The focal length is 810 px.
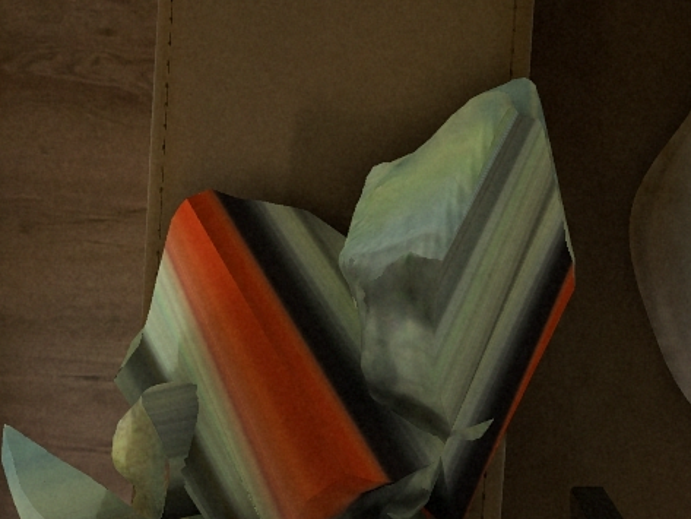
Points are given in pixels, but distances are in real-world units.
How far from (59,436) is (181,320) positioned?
2.812 ft

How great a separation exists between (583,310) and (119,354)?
2.088 ft

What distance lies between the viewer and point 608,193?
1.451 ft

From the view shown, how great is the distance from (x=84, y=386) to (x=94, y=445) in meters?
0.07

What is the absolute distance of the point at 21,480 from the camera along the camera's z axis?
168mm

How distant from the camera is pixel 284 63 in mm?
207

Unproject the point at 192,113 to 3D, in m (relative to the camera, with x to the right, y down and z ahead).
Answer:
(-0.039, -0.038, 0.212)

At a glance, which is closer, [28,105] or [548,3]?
[548,3]

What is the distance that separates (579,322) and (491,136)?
30.9cm

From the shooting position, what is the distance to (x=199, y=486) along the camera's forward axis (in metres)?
0.16

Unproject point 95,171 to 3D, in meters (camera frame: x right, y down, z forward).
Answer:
(-0.280, -0.100, 0.933)

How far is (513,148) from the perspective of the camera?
17.3 cm

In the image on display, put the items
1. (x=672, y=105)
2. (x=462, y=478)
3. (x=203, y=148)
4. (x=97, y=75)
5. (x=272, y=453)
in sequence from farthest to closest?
(x=97, y=75) → (x=672, y=105) → (x=203, y=148) → (x=462, y=478) → (x=272, y=453)

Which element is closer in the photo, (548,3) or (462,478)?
(462,478)

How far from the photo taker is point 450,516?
15.9 centimetres

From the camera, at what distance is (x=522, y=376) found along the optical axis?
0.610 ft

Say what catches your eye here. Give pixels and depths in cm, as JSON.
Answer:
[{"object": "pale green cloth", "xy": [446, 298], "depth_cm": 14.9}]

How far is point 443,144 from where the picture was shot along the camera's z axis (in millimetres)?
168
